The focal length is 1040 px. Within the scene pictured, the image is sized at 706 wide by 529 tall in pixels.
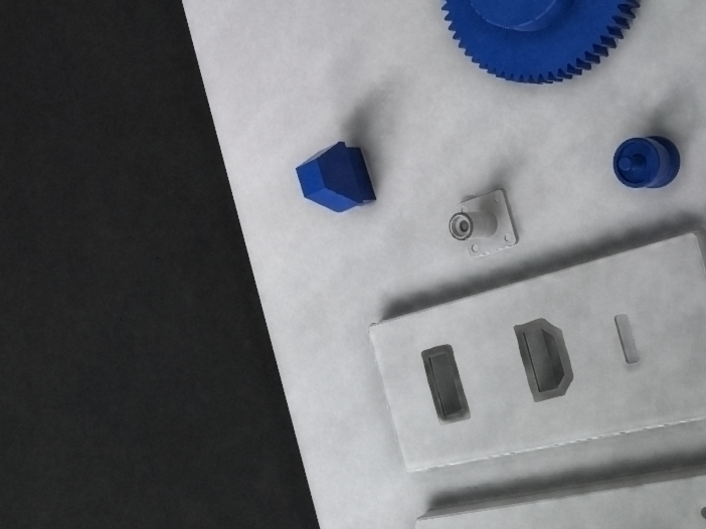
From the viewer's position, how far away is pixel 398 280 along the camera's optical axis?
1.132 feet

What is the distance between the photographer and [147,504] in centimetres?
44.4

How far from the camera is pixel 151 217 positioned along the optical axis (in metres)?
0.42

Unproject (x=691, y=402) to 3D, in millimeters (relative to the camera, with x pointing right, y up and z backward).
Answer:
(93, -38, -278)

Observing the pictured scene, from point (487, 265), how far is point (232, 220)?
0.12 meters

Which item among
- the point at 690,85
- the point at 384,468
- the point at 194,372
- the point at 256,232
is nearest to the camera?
the point at 690,85

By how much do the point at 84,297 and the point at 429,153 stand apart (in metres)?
0.19

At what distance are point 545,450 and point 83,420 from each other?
9.00 inches

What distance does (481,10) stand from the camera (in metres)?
0.29

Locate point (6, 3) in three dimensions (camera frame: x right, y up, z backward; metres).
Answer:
(-0.148, 0.112, -0.468)

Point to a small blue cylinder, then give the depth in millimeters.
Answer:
[661, 166], 272 millimeters

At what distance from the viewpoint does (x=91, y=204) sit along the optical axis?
446mm

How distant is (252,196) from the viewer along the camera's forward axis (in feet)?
1.25

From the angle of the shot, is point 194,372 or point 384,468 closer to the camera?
point 384,468

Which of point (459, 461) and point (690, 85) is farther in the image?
point (459, 461)

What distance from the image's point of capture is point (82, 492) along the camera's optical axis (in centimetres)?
46.9

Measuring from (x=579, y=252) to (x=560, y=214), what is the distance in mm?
13

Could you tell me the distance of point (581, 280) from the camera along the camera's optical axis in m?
0.29
